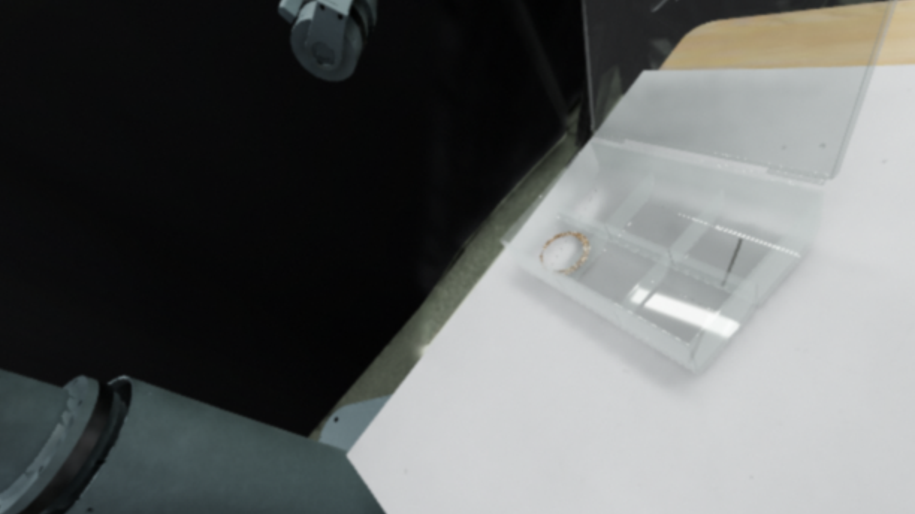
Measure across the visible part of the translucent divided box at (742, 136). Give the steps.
Actual size: about 18.3 cm
Edges: (587, 84), (840, 169)
Size in the image = sqrt((840 - 587)^2 + (169 - 84)^2) = 267 px
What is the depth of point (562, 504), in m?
0.272
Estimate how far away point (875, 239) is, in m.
0.254
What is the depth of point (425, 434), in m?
0.356
